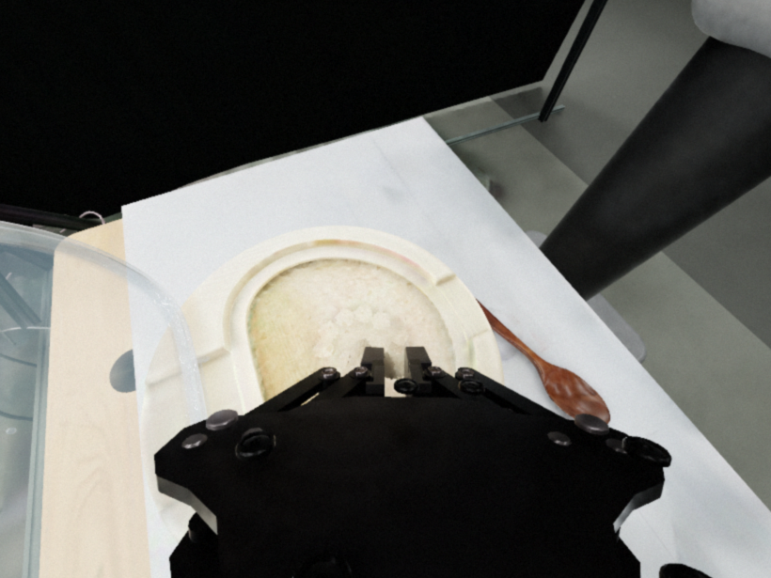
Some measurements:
Input: How far do I shift left or right to line up with the brown wooden spoon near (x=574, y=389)? Round it. Tell me briefly.
Output: Should be 19 centimetres to the right.
Input: distance camera the brown wooden spoon
Round it. Tell me briefly.
Output: That's 29 centimetres.
